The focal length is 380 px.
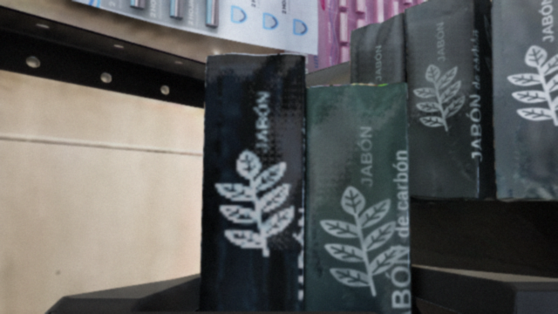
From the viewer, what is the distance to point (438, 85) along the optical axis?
7.47 inches

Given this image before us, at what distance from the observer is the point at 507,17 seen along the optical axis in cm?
17.0

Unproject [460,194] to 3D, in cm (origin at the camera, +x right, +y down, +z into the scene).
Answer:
(8.4, 1.8, 17.8)

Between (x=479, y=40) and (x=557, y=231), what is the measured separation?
11.0 centimetres

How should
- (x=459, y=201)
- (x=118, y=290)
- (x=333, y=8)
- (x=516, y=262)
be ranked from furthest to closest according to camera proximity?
1. (x=333, y=8)
2. (x=459, y=201)
3. (x=516, y=262)
4. (x=118, y=290)

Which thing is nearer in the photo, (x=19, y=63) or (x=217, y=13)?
(x=19, y=63)

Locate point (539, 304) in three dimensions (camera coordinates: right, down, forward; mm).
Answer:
(52, 30, 77)

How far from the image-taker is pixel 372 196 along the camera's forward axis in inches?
4.94

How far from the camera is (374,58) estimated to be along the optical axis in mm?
218

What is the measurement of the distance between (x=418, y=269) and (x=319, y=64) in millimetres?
407

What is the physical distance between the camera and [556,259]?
0.20 m

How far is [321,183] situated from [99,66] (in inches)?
10.28

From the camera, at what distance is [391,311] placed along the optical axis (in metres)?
0.12

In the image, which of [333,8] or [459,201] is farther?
[333,8]

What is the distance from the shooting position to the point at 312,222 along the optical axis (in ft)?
0.41

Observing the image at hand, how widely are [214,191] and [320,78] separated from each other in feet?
0.76

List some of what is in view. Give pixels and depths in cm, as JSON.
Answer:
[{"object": "black soap bar", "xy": [268, 167], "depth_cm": 12.8}]

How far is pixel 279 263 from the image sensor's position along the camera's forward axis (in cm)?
12.5
